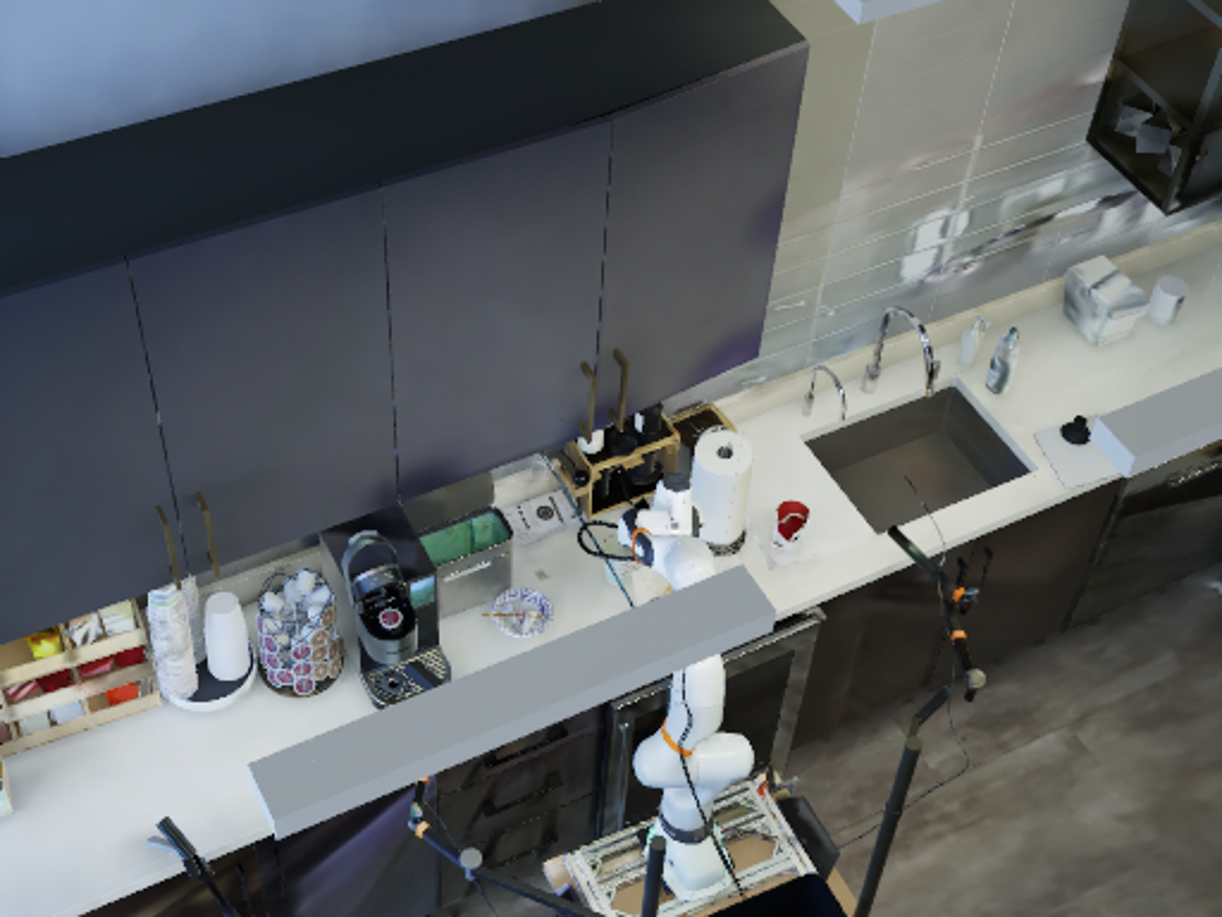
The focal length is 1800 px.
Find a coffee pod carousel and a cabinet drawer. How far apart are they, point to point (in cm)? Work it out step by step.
Coffee pod carousel: at (280, 607), depth ≈ 417.7 cm
Cabinet drawer: at (495, 796), depth ≈ 445.5 cm
Difference in the image plane ≈ 68.5 cm
Depth difference = 445.5 - 417.7 = 27.8 cm
Straight-line distance = √(difference in the image plane² + depth difference²) = √(68.5² + 27.8²) = 73.9 cm
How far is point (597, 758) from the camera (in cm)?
457.9
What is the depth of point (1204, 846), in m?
5.11
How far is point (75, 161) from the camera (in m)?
3.22
